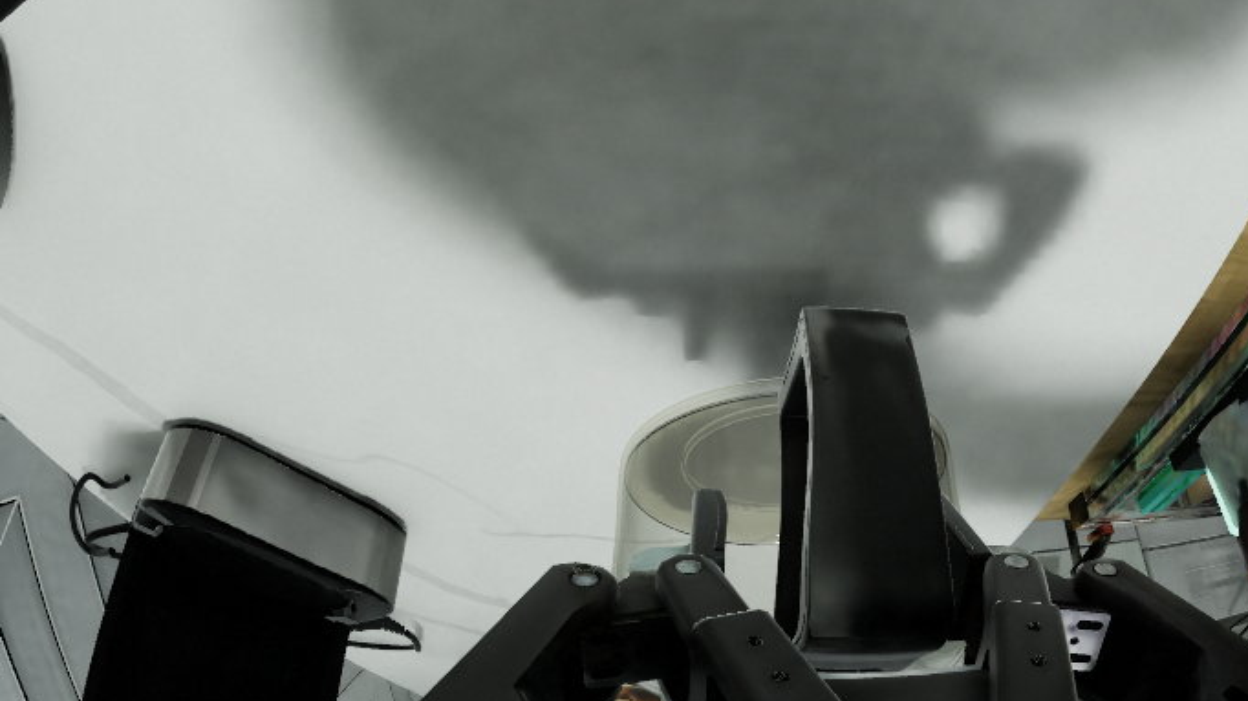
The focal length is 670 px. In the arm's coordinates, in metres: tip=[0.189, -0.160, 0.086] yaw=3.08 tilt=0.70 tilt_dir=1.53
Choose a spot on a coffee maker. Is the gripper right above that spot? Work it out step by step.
Coffee maker: pixel (207, 659)
Going straight down, the gripper lands at: (806, 411)
Gap right in the image ≈ -0.304 m
Gap up in the image ≈ -0.180 m
Image right, in the arm's axes = (cos(yaw), sin(yaw)) = (cos(3.08), sin(3.08)) = (-0.998, 0.062)
Image up, in the arm's axes = (-sin(yaw), cos(yaw)) = (-0.062, -0.998)
Move = gap right * image right + gap up * image up = -0.304 * (-0.998, 0.062) + (-0.180) * (-0.062, -0.998) = (0.315, 0.161) m
Target = tip + move = (0.189, -0.160) + (0.315, 0.161) = (0.504, 0.001) m
Length of the move = sqrt(0.315^2 + 0.161^2) = 0.354 m
Lined up (within 0.02 m)? 0.354 >= 0.02, so no
